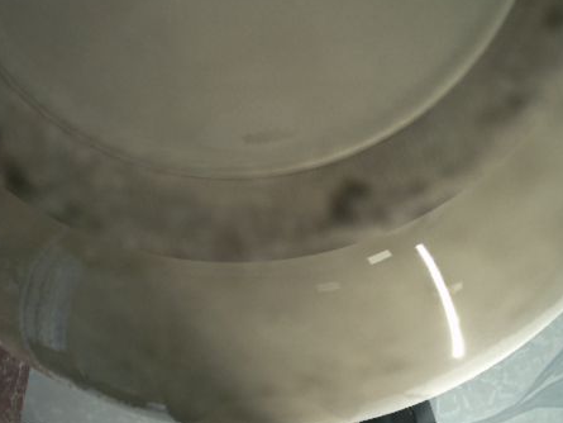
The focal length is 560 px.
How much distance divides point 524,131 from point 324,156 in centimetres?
1.3

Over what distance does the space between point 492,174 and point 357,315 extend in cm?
1.4

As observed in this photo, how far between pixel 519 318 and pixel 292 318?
2.1 centimetres

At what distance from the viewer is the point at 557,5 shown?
37mm

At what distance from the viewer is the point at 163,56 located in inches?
1.49

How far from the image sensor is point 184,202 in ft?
0.12

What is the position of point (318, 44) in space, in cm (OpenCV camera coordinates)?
(0.2, -1.1, 3.8)

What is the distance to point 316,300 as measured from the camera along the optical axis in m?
0.04

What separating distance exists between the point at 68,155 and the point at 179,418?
3.0 centimetres

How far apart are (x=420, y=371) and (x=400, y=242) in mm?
16

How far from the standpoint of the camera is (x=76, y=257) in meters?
0.04

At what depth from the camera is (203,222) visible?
0.122 feet

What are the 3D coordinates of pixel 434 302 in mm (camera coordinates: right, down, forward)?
(11, 7, 41)

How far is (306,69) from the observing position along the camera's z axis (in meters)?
0.04

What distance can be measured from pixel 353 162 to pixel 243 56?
1.0 centimetres

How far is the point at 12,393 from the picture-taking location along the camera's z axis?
60.1cm

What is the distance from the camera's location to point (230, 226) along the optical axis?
0.122ft

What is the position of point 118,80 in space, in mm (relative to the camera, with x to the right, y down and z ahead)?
(-11, -9, 38)
